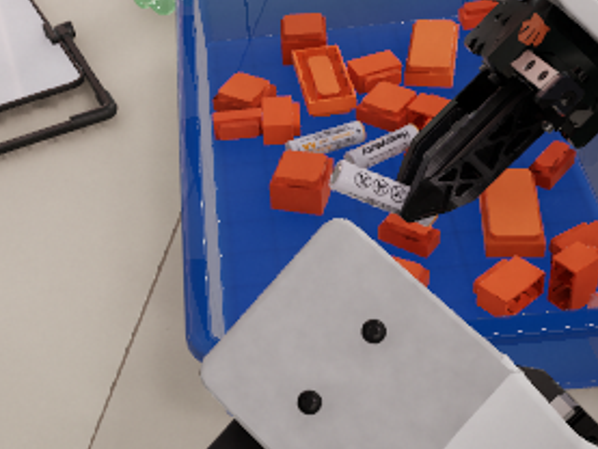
Q: Would you say the long orange block at (331, 93) is behind the white battery at (387, 191), depth-wise, from the camera's view?
a. Yes
b. No
A: a
Q: what is distance of the surface at (178, 227) to the camera
a. 1348 mm
b. 692 mm
A: b
Q: Guess how far the surface at (46, 402) is from the lens.
a. 1045 mm
b. 594 mm
A: b
Q: how far between the white battery at (387, 191) and the long orange block at (331, 93)
a. 380 mm
b. 574 mm
c. 166 mm
d. 251 mm
A: d
